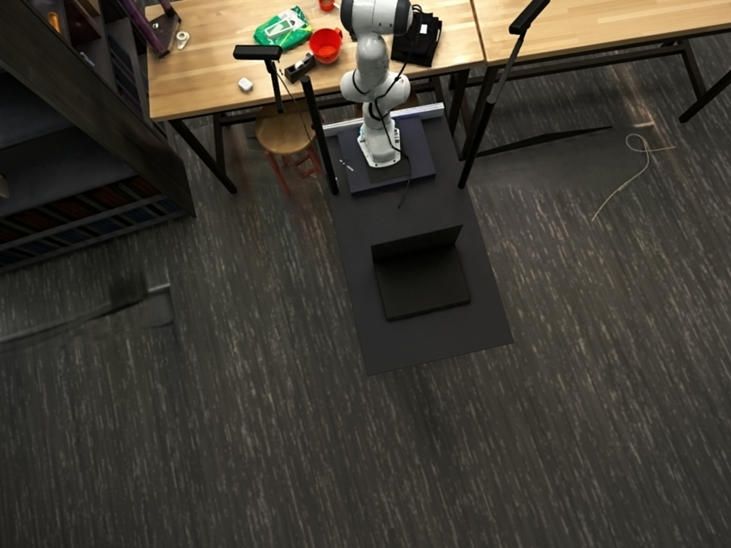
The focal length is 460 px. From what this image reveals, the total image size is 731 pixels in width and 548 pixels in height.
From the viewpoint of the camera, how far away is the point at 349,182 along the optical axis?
1.971 meters

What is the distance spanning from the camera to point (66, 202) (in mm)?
2470

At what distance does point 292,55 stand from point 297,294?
135.4cm

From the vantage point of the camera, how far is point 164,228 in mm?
2990

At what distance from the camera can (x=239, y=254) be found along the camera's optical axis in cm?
291.8

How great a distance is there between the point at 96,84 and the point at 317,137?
4.038 feet

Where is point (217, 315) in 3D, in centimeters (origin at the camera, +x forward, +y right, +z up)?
(283.9, -91.9, -26.0)

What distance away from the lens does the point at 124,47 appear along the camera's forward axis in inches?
112.30

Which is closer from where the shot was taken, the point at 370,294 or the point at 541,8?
the point at 541,8

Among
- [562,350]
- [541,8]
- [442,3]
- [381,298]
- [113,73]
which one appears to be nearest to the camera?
[541,8]

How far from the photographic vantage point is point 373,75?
4.888 ft

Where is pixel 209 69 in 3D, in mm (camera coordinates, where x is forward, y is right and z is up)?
(2094, -711, 933)

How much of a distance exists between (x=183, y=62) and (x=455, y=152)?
131.4cm

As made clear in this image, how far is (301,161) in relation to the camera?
281.1cm

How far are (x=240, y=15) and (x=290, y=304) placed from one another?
156.1 centimetres

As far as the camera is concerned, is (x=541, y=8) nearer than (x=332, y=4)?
Yes

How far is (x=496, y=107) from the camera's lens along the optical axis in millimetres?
3027

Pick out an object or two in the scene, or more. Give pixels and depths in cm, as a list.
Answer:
- large red cup [320, 40]: 205.7 cm
- black tape dispenser [290, 70]: 202.7 cm
- laptop computer [401, 262]: 189.7 cm
- purple columned structure [157, 34]: 212.9 cm
- green wet wipes pack [292, 33]: 206.9 cm
